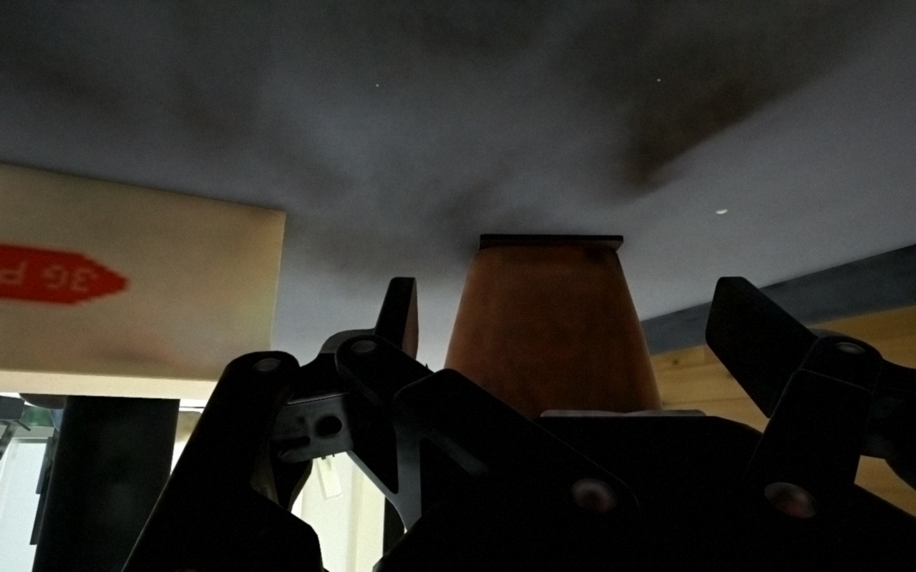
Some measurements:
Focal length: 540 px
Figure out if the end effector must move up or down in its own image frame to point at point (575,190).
up
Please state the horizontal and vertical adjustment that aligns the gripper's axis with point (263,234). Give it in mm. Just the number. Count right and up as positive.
[-94, 12]
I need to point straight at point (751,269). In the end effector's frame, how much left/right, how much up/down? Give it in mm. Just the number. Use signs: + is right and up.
[98, -22]
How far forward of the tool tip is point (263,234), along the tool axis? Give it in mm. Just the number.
14
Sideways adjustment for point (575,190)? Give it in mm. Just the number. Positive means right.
5
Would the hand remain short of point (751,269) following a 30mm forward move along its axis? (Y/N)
Y
